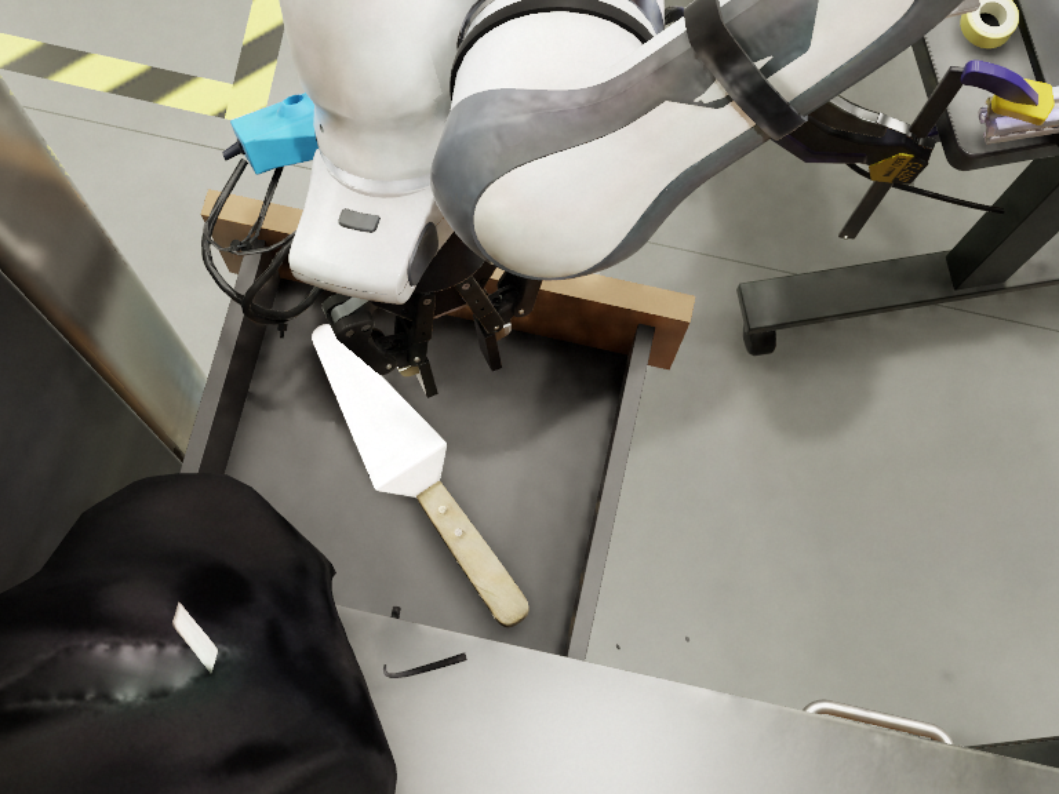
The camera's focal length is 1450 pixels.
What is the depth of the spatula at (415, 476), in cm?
103.9
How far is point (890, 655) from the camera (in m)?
1.732
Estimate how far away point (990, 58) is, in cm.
104.7
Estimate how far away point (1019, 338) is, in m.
1.840
